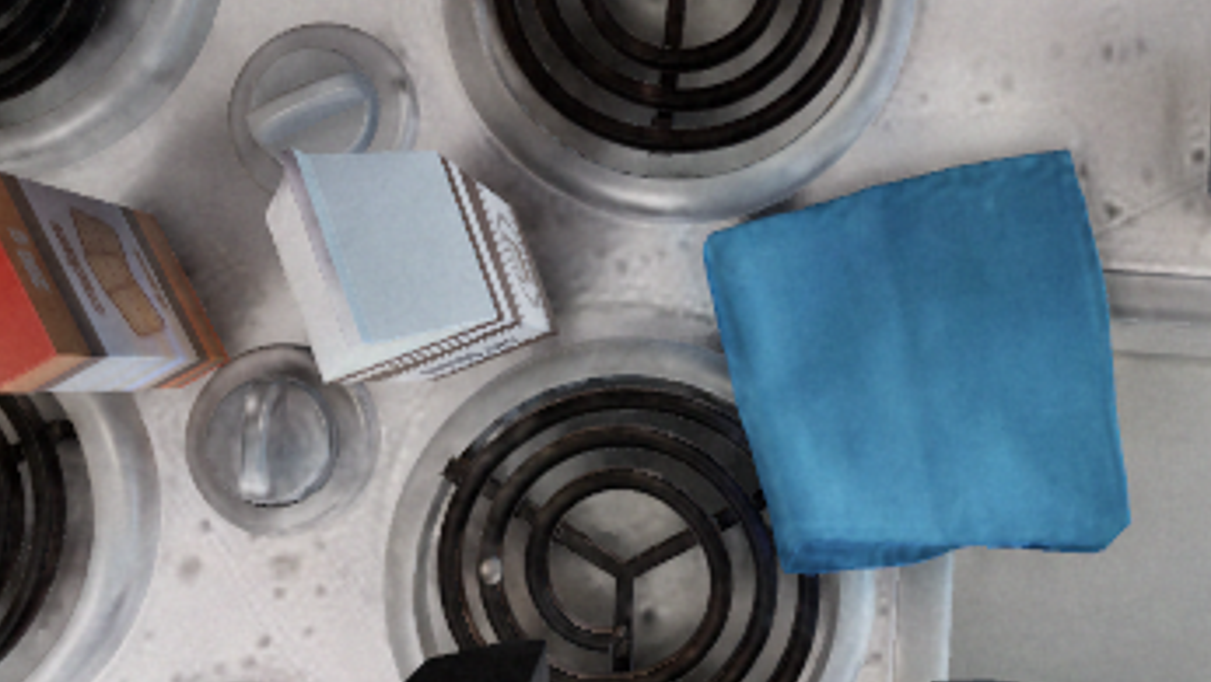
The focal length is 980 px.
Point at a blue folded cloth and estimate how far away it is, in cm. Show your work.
Pixel: (911, 435)
Edge pixels: (742, 422), (1109, 340)
Apparent span = sqrt((1109 - 742)^2 + (422 - 340)^2) = 376 px
Physical span ≈ 10.3 cm
Distance = focal length * physical span / apparent span = 980 * 10.3 / 376 = 26.8 cm
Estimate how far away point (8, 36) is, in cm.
26.9
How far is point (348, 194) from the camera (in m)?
0.19
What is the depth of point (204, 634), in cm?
27.7
